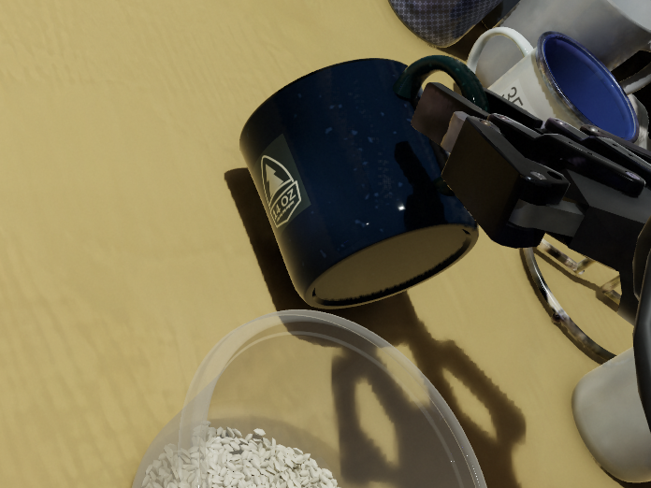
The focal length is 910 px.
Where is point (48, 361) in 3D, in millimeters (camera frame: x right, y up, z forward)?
(-112, -48, 364)

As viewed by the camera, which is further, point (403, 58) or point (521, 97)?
point (403, 58)

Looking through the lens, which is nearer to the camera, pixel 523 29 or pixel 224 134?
pixel 224 134

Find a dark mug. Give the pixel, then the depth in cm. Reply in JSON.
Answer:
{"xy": [309, 150], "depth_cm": 43.3}

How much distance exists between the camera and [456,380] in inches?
20.61

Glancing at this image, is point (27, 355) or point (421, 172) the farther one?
point (421, 172)

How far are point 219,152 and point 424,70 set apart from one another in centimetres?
12.7

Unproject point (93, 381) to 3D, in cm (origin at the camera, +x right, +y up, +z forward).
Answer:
(-9.6, -5.7, 37.3)

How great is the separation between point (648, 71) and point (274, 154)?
42.1cm

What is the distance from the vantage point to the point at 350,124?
1.413 feet

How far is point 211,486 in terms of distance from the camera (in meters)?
0.37

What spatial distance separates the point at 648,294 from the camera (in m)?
0.19

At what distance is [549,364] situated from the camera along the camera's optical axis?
0.59 m

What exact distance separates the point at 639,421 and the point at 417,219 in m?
0.22

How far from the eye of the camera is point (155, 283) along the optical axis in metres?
0.42

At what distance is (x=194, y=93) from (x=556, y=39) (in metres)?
0.29

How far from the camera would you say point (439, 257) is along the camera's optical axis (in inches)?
18.61

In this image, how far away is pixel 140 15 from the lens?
51.9 cm
